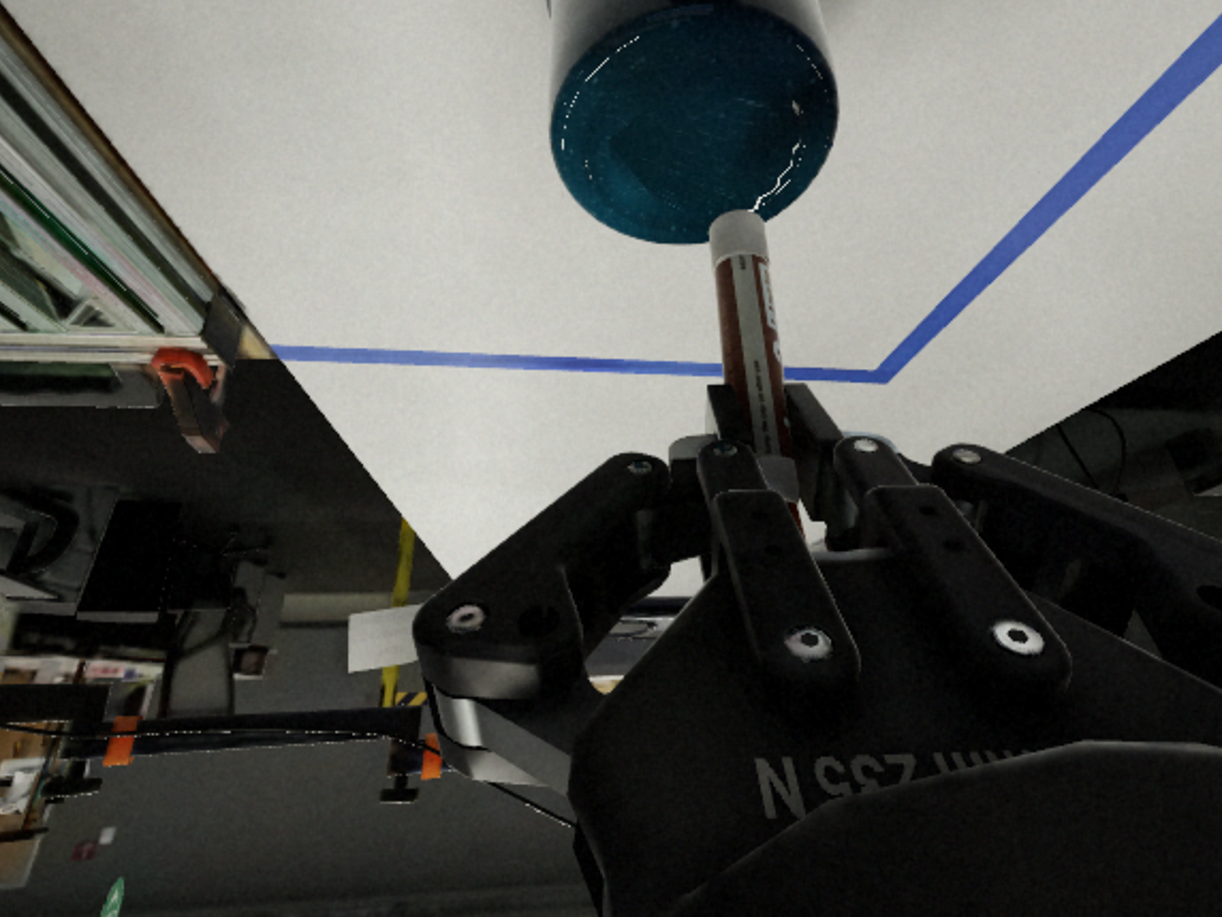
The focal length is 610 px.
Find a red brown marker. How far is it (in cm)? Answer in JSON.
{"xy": [740, 242], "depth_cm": 18.3}
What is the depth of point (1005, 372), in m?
0.552
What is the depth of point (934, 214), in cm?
36.5
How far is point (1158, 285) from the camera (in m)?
0.438
